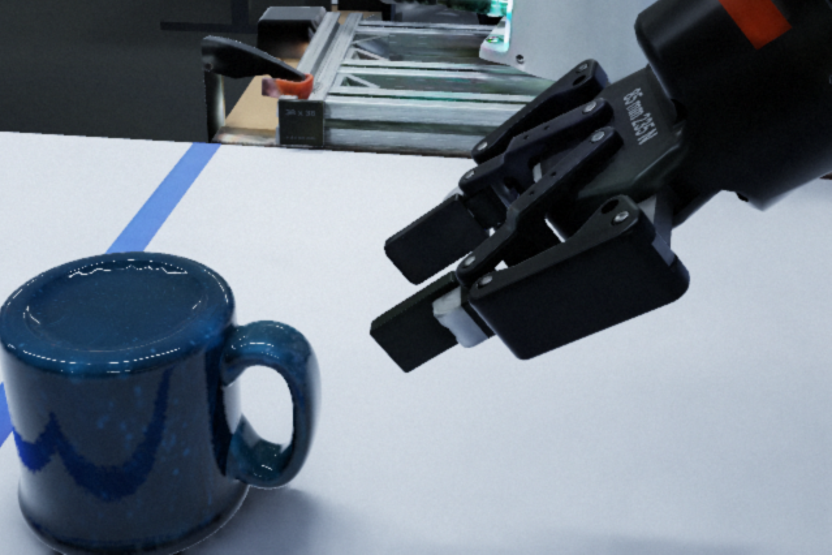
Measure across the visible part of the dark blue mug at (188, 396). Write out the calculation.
True size: about 12.3 cm
Edges: (10, 421), (321, 379)
Apparent size = sqrt((321 - 10)^2 + (421 - 379)^2) = 314 px
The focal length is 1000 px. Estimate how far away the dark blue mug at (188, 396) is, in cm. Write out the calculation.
Depth = focal length * true size / apparent size = 1000 * 12.3 / 314 = 39.2 cm
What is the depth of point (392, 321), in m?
0.34
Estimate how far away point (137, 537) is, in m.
0.40
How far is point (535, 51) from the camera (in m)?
0.78
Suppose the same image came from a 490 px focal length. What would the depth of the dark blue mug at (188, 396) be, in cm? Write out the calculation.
Depth = focal length * true size / apparent size = 490 * 12.3 / 314 = 19.2 cm
